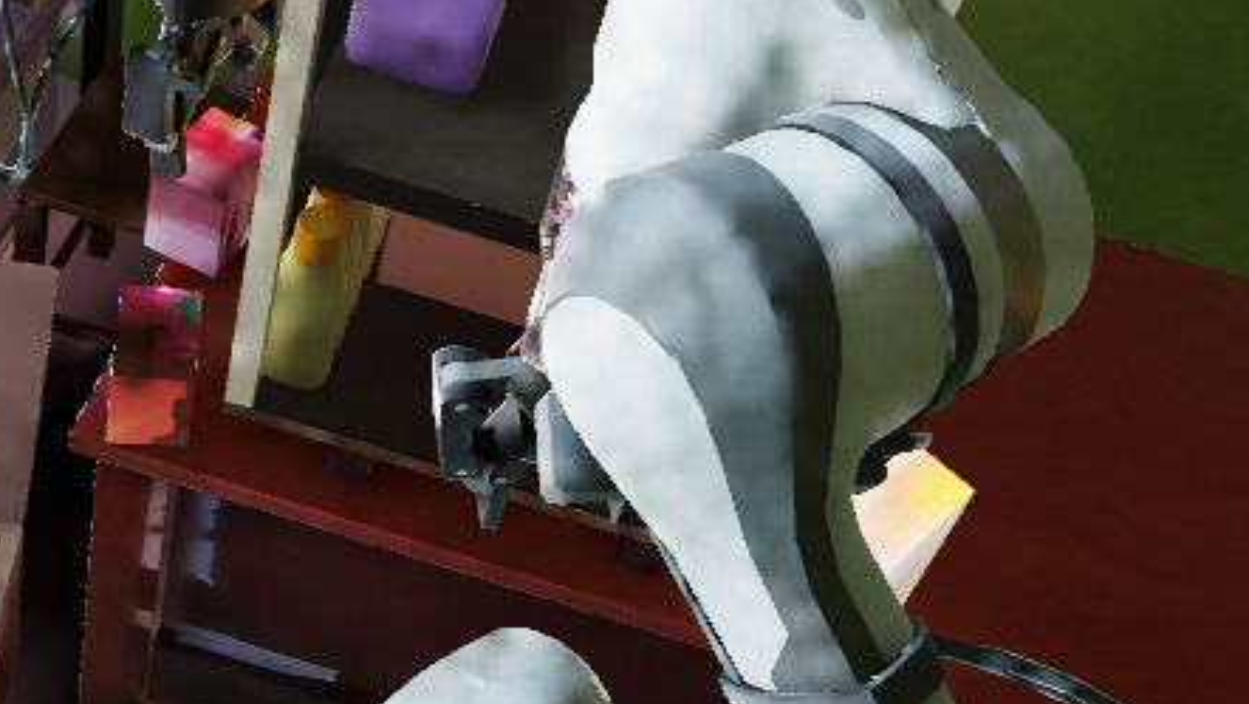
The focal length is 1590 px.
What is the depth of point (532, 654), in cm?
78.7
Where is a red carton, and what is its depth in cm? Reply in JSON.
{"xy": [154, 400], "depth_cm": 91.2}
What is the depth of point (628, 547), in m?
0.932
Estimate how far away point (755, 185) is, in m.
0.430
